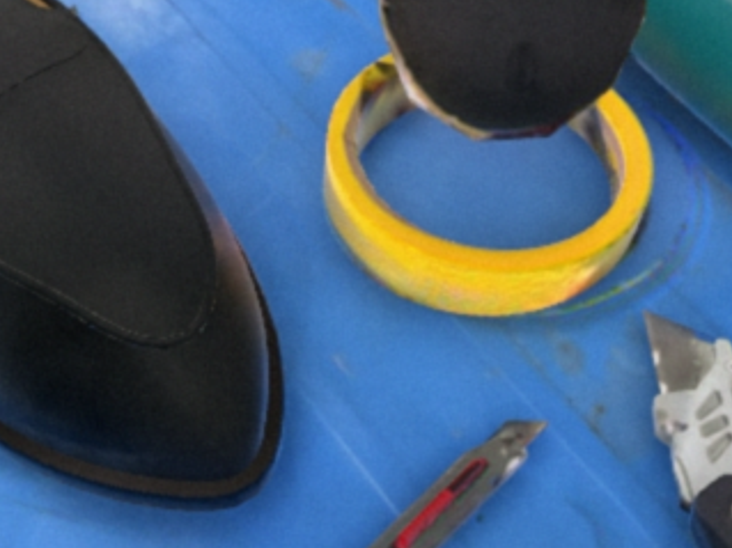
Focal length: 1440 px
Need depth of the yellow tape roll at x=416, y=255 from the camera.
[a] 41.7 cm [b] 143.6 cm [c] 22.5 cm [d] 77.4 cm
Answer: a
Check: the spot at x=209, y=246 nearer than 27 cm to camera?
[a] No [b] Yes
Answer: a
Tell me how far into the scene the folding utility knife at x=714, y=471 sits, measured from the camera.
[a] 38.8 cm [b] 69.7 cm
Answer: a
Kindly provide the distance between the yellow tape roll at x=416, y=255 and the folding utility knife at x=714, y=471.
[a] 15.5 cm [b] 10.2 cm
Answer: b
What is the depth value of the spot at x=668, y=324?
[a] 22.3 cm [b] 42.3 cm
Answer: b
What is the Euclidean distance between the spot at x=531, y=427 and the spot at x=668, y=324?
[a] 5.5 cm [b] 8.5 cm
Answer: a
